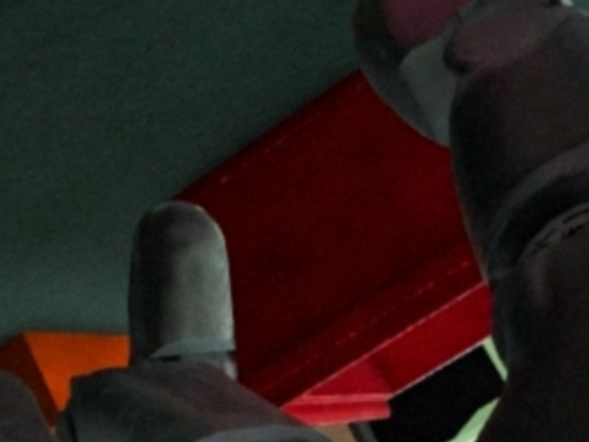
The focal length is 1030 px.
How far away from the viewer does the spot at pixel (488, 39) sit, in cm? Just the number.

10.9

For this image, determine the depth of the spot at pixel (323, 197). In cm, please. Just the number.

30.6

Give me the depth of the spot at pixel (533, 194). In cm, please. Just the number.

8.8

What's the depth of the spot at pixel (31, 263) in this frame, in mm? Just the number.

318

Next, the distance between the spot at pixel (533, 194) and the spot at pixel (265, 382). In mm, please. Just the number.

218

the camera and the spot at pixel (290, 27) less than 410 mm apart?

yep

